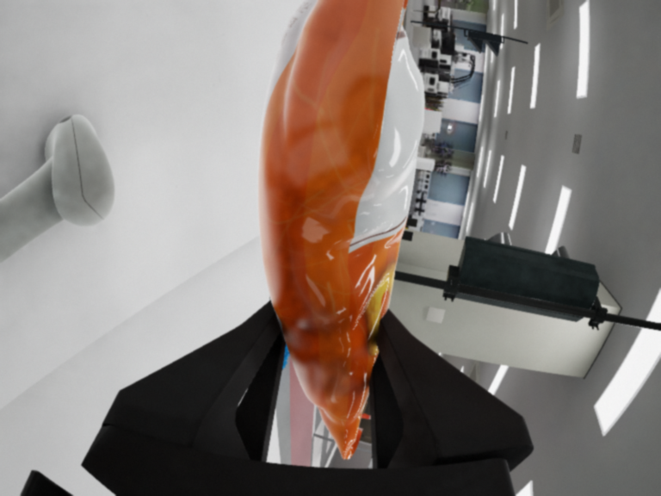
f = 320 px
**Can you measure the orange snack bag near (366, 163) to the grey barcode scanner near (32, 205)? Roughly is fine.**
18 cm

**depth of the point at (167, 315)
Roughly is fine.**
37 cm

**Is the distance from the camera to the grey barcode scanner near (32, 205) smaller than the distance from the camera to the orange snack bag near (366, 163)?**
no

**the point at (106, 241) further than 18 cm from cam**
yes

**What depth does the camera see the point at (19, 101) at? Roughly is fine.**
12 cm

